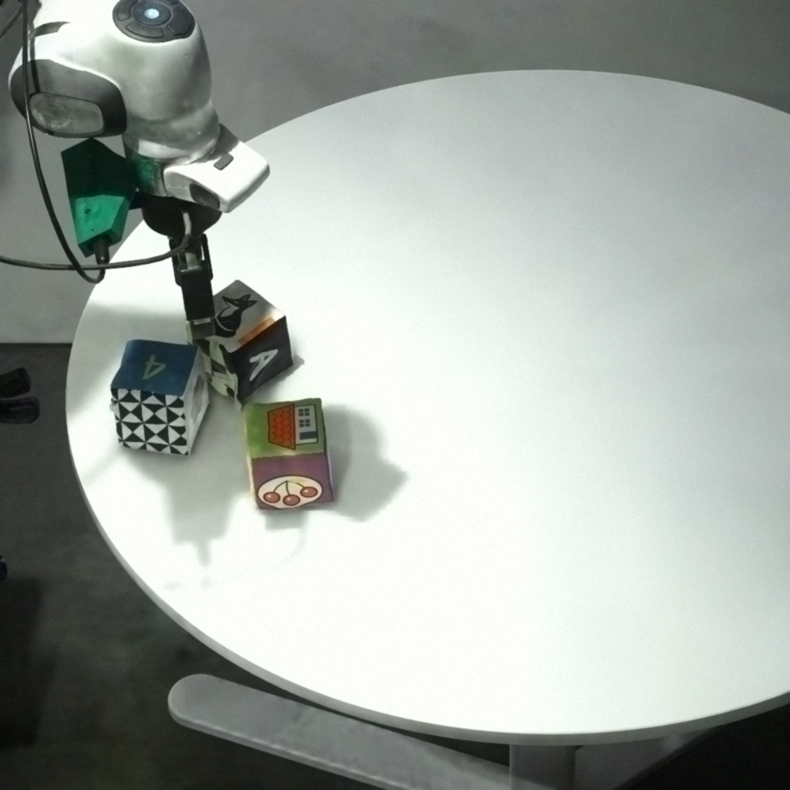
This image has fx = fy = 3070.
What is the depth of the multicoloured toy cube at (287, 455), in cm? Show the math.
Physical size ≈ 10.5 cm
Opposite edges: (282, 402), (293, 508)
Size in pixels = √((293 - 282)² + (508 - 402)²) = 107 px
Distance from the camera = focal length × physical size / size in pixels = 3070 × 10.5 / 107 = 301.3 cm
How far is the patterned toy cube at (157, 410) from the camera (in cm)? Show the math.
Physical size ≈ 11.0 cm
Opposite edges: (153, 451), (164, 342)
Size in pixels = √((164 - 153)² + (451 - 342)²) = 110 px
Distance from the camera = focal length × physical size / size in pixels = 3070 × 11.0 / 110 = 307.0 cm
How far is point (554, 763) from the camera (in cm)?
356.6
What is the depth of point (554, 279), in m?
3.278
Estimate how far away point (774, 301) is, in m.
3.243
